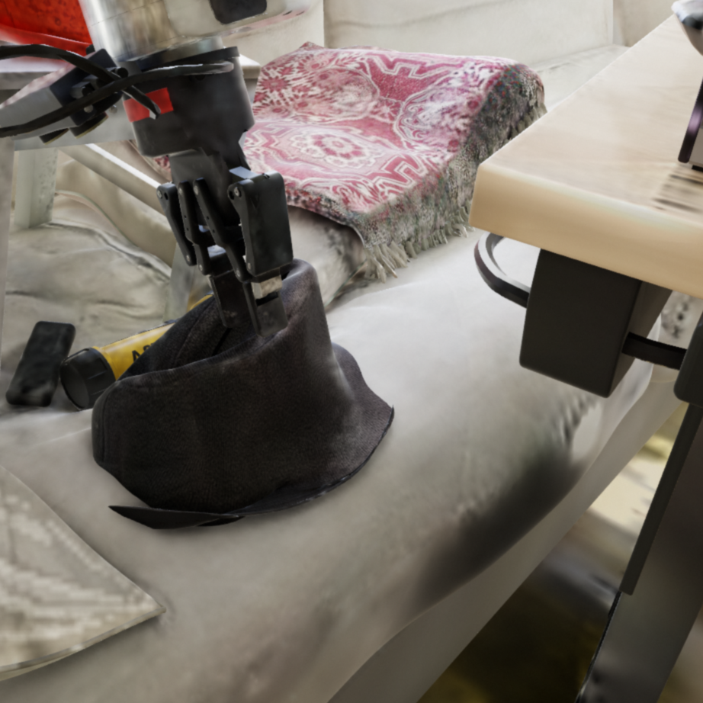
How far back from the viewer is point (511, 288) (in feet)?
1.267

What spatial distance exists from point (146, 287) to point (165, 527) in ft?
1.253

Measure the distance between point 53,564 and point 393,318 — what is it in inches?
15.38

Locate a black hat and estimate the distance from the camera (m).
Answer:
(261, 446), 0.603 m

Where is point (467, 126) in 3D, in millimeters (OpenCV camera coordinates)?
(134, -261, 1012)

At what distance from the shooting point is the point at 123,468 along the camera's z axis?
0.594 metres

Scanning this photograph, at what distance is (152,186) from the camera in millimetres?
839

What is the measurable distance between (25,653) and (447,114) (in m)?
0.769

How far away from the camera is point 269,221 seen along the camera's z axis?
509 mm

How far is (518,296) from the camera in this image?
38.2 centimetres

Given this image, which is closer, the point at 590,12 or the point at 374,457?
the point at 374,457

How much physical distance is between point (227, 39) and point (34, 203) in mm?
392

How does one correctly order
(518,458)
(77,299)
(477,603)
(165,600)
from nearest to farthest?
(165,600) → (518,458) → (77,299) → (477,603)

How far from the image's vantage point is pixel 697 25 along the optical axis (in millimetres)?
315

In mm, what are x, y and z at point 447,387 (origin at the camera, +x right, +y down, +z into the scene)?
(80, 30, 735)

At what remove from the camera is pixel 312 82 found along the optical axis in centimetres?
111.5

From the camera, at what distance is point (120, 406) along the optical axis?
0.587 meters

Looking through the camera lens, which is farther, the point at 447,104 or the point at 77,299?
the point at 447,104

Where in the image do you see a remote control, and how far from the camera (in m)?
[44,347], 0.769 m
